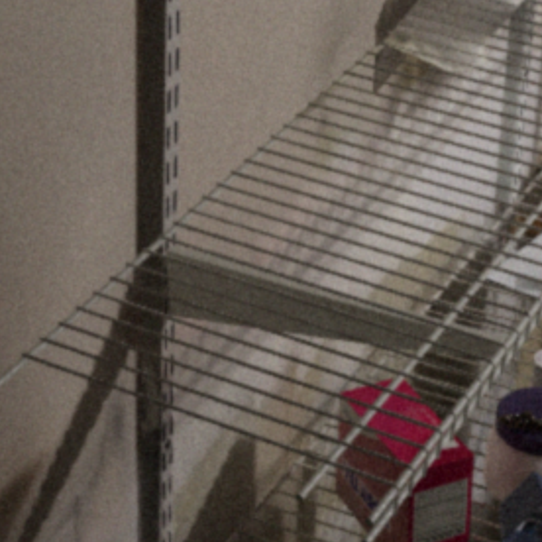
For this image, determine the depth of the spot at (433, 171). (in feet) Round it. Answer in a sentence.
The estimated depth of the spot at (433, 171) from the camera is 8 ft.
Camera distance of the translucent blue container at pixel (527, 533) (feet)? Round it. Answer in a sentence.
In this image, the depth of the translucent blue container at pixel (527, 533) is roughly 7 ft.
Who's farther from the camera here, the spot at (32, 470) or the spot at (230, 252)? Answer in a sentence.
In this photo, of the spot at (32, 470) and the spot at (230, 252), the more distant one is the spot at (230, 252).
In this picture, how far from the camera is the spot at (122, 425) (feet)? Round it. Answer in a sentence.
The spot at (122, 425) appears at a camera distance of 6 ft.
